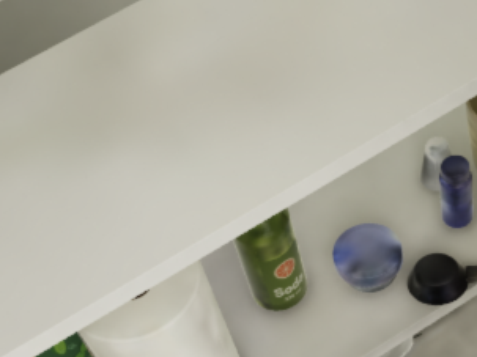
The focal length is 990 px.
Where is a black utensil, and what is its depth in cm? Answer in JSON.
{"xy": [444, 287], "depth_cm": 96.4}
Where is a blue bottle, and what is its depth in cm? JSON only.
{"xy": [451, 203], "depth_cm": 99.3}
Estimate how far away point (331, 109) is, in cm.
76.7
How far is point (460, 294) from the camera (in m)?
0.975
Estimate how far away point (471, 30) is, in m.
0.788
